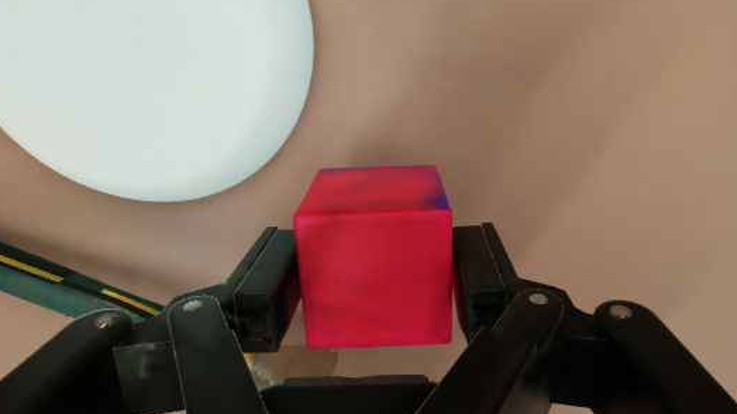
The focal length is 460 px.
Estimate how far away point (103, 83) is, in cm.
22.5
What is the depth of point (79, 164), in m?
0.237
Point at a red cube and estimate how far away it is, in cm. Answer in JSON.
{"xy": [348, 286], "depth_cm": 14.8}
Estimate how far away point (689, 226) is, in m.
0.272
